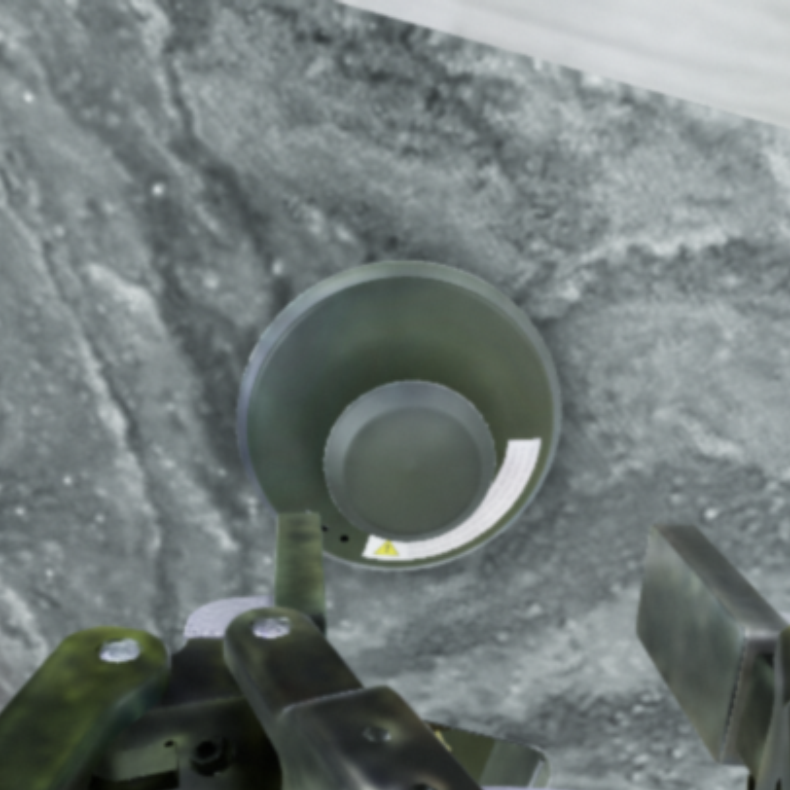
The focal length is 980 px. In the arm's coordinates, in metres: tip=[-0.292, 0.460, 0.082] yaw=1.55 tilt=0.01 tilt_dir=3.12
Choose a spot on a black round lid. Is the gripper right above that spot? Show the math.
Black round lid: at (421, 466)
Where the gripper would land: (441, 467)
Gap right in the picture ≈ -0.005 m
Gap up in the picture ≈ 0.001 m
Picture right, in the arm's axes = (cos(yaw), sin(yaw)) = (cos(1.55), sin(1.55)) = (0.021, 1.000)
Picture up, in the arm's axes = (-sin(yaw), cos(yaw)) = (-1.000, 0.021)
Move = gap right · picture right + gap up · picture up = -0.005 · (0.021, 1.000) + 0.001 · (-1.000, 0.021) = (-0.001, -0.005) m
New position = tip + move = (-0.292, 0.460) + (-0.001, -0.005) = (-0.293, 0.455) m
Length of the move = √((-0.001)² + (-0.005)²) = 0.005 m
Lined up (within 0.02 m)? 0.005 < 0.02, so yes
